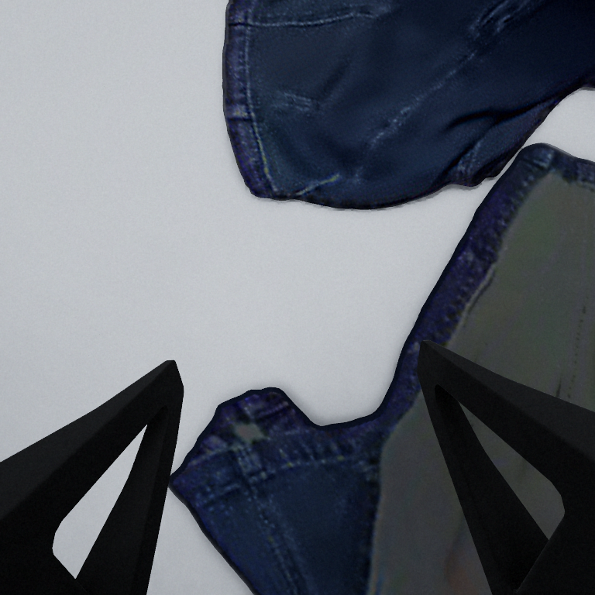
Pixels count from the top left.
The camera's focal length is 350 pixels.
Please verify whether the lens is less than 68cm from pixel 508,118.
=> yes
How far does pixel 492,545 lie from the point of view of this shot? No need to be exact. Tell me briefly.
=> 8cm from the camera.
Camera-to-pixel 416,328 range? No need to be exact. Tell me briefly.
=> Maybe 25cm.
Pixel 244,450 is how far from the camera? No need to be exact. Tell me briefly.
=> About 23cm.
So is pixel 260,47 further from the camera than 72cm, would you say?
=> no
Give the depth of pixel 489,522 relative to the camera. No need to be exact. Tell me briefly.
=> Looks like 9cm.
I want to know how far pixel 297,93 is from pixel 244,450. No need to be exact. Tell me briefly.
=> roughly 28cm
